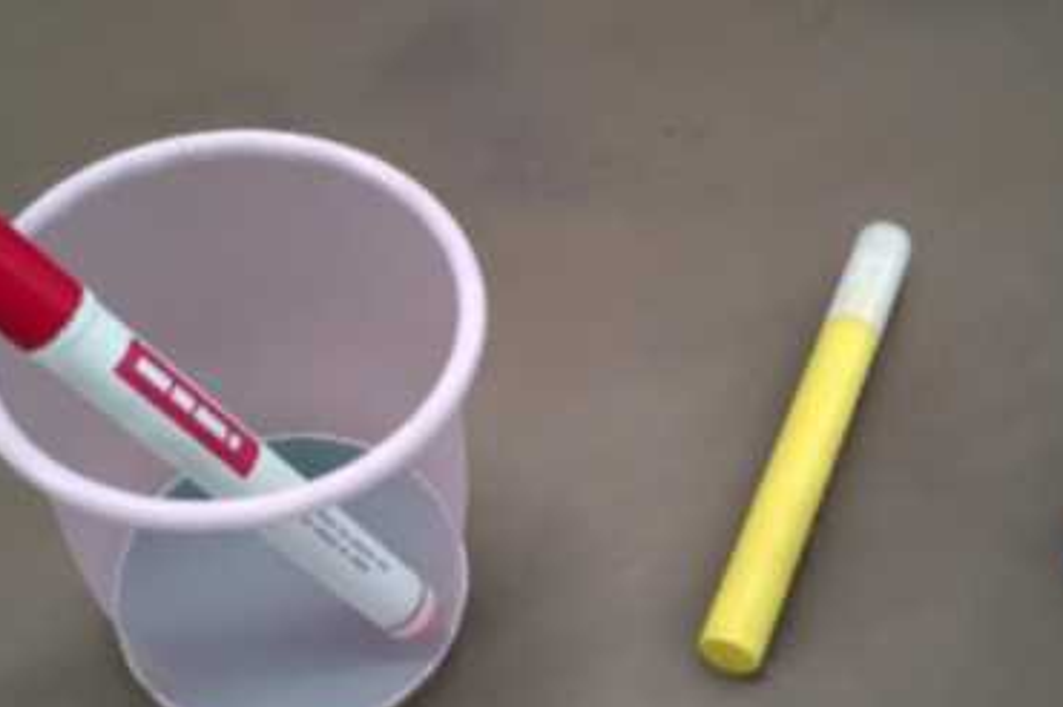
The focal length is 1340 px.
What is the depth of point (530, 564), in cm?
31.3
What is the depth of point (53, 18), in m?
0.42
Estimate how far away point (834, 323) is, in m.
0.34
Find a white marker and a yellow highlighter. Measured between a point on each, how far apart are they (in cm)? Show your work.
White marker: at (139, 380), depth ~ 23.4 cm
Yellow highlighter: at (757, 579), depth ~ 29.7 cm
Offset in the image plane ~ 12.6 cm
Depth offset = 29.7 - 23.4 = 6.3 cm
Straight-line distance = sqrt(offset in the image plane**2 + depth offset**2) = sqrt(12.6**2 + 6.3**2) = 14.1 cm
